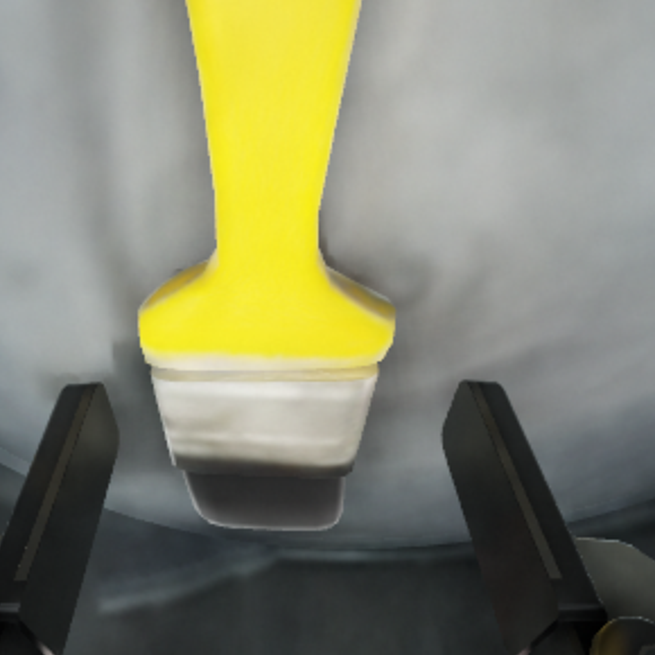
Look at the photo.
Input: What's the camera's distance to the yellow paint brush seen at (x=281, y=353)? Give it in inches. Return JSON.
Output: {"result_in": 3.6}
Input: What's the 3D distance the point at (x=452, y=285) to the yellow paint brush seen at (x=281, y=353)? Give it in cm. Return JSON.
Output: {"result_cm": 3.9}
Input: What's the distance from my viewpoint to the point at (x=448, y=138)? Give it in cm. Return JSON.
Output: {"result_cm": 7.8}
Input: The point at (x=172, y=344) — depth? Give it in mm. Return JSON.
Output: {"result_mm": 87}
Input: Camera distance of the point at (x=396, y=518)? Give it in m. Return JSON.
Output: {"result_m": 0.176}
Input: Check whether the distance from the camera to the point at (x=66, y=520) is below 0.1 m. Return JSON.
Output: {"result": true}
